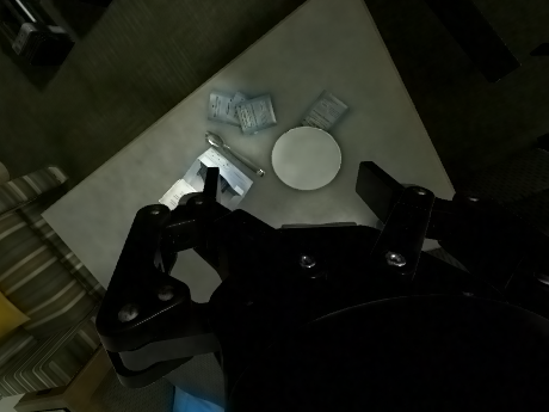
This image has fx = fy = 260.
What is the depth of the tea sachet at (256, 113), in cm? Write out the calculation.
True size: about 7.3 cm
Edge pixels: (239, 119), (273, 109)
Size in pixels = sqrt((273 - 239)^2 + (119 - 109)^2) = 35 px
Distance = focal length * true size / size in pixels = 260 * 7.3 / 35 = 54.2 cm
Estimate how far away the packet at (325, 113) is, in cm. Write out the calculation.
True size: about 6.6 cm
Edge pixels: (315, 127), (337, 99)
Size in pixels = sqrt((337 - 315)^2 + (127 - 99)^2) = 36 px
Distance = focal length * true size / size in pixels = 260 * 6.6 / 36 = 47.7 cm
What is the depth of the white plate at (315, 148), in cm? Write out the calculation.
True size: about 14.0 cm
Edge pixels: (272, 158), (341, 158)
Size in pixels = 341 - 272 = 69 px
Distance = focal length * true size / size in pixels = 260 * 14.0 / 69 = 52.8 cm
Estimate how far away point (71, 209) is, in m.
0.850
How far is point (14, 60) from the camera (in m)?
1.253
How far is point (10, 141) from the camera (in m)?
1.492
